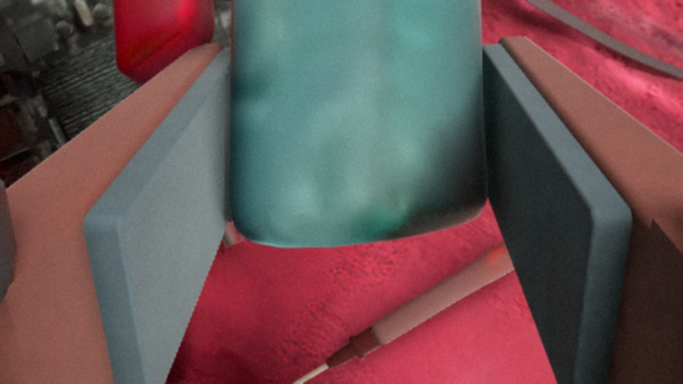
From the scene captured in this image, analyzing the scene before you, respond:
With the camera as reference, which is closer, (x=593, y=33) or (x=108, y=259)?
(x=108, y=259)

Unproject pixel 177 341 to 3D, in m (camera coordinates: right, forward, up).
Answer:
(-0.017, 0.071, -0.015)

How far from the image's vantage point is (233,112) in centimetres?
9.5

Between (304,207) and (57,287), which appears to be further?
(304,207)

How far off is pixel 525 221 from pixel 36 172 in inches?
1.96

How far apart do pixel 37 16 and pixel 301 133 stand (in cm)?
20.3

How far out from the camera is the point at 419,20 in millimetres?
88

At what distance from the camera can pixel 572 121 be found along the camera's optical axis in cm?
7.1

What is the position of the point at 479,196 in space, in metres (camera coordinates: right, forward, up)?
(0.019, 0.094, -0.001)

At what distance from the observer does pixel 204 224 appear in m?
0.083

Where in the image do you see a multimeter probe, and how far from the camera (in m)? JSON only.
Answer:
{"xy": [380, 334], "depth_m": 0.254}

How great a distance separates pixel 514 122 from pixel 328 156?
22 mm

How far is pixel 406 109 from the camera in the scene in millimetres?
86

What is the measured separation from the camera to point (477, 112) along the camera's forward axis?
0.315ft

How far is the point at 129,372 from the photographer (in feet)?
0.200

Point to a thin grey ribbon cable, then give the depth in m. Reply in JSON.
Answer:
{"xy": [594, 35], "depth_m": 0.244}

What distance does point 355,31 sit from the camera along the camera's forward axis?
8.6cm

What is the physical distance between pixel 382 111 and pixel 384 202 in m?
0.011

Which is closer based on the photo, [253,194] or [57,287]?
[57,287]
